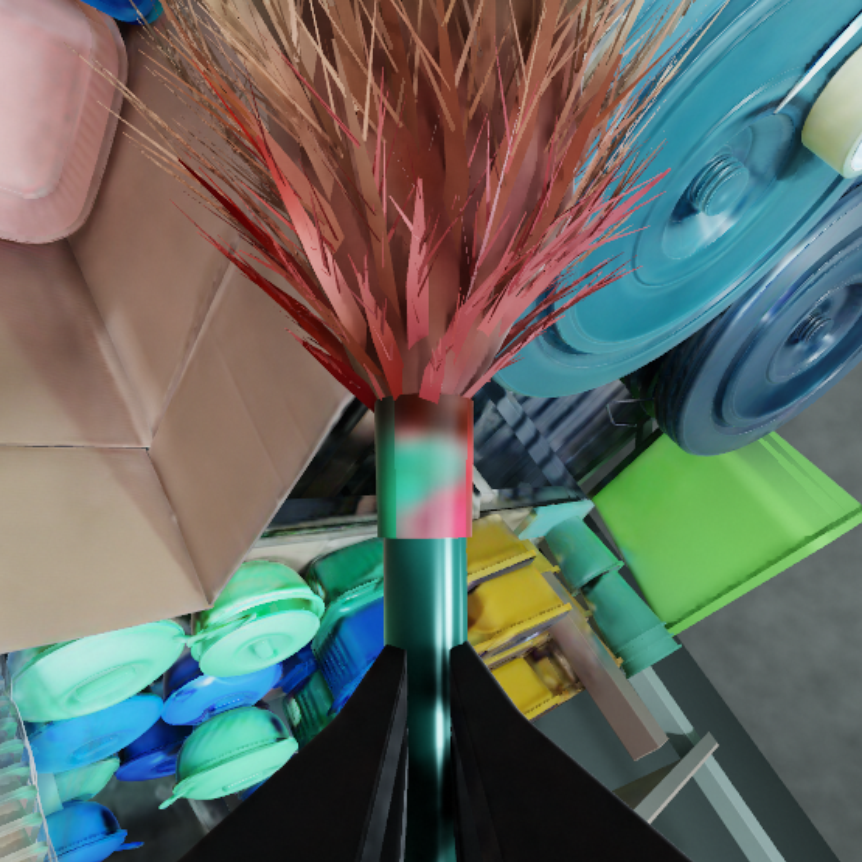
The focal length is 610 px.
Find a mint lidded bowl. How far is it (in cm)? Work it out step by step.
Position in the image: (250, 648)
Edge pixels: (202, 672), (316, 615)
Size in pixels = √((316 - 202)² + (672 - 615)²) = 127 px
Physical size ≈ 17.7 cm
Distance = focal length × physical size / size in pixels = 610 × 17.7 / 127 = 85.0 cm
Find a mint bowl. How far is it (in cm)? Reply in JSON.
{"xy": [261, 727], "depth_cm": 95.0}
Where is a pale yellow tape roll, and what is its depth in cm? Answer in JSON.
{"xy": [858, 104], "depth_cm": 46.7}
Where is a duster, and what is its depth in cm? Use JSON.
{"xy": [413, 238], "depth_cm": 8.7}
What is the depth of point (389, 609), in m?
0.10
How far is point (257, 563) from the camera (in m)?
0.87
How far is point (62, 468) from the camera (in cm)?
65.1
